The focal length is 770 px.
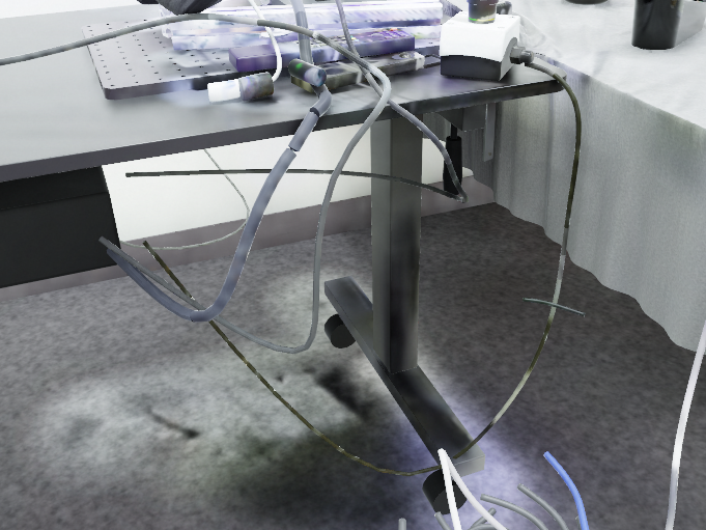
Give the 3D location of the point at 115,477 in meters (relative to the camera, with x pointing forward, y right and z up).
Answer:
(1.337, -0.412, -0.369)

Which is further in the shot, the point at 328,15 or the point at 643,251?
the point at 328,15

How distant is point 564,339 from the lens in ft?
5.392

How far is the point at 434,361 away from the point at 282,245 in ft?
2.014

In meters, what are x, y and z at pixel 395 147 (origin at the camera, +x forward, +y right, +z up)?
(1.126, 0.062, 0.171)

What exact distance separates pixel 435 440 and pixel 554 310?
0.326 metres

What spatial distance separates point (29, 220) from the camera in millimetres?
848

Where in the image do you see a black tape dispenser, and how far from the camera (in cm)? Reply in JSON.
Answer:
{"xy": [666, 32], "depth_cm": 93.9}

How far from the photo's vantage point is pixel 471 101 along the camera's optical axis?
83.7 centimetres

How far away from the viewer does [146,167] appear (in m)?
1.804

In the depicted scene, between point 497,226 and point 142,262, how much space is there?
931mm

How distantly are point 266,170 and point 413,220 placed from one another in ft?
0.795

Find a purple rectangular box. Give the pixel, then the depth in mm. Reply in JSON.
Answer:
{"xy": [364, 45], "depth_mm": 897}

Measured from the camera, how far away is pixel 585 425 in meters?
1.417

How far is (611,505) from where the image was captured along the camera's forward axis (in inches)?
49.41

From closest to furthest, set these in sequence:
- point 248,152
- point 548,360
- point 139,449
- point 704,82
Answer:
point 704,82
point 139,449
point 548,360
point 248,152

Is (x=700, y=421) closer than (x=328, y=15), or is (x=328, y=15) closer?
(x=328, y=15)

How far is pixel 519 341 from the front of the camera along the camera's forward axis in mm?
1641

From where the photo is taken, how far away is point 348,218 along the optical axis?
2.062 m
